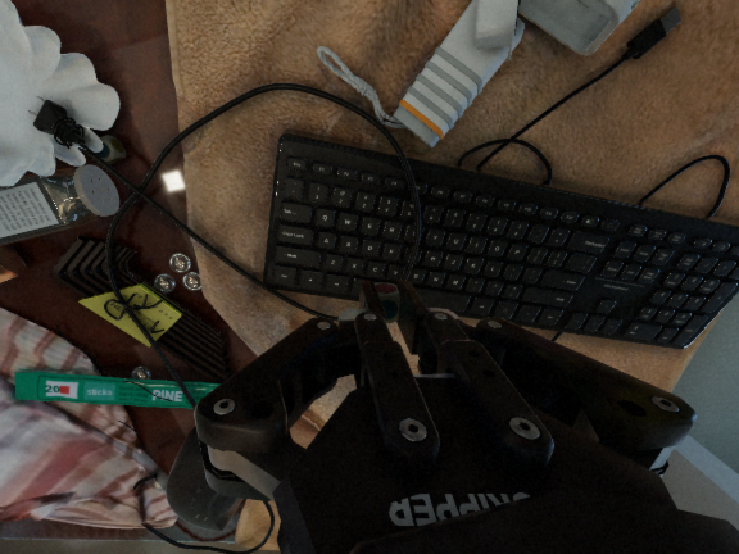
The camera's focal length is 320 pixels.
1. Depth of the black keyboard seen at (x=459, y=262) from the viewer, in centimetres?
About 29.7 centimetres.
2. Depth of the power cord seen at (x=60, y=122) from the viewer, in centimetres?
About 20.2 centimetres.
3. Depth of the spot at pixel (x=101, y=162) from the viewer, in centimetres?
About 21.1 centimetres.
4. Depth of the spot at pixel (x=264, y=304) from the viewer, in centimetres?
About 28.9 centimetres.
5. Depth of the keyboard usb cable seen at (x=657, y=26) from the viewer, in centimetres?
About 25.9 centimetres.
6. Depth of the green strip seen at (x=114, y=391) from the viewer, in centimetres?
About 29.2 centimetres.
